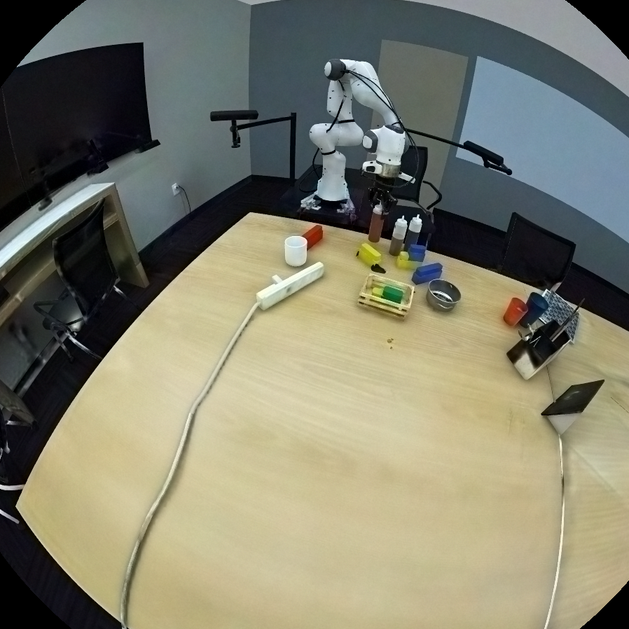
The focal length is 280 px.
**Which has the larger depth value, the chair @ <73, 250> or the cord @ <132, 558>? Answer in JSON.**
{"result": "chair"}

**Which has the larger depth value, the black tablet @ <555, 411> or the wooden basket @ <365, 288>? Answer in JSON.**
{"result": "wooden basket"}

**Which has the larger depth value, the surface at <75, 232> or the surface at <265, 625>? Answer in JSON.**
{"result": "surface at <75, 232>"}

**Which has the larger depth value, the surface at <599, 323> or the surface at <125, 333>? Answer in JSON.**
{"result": "surface at <599, 323>"}

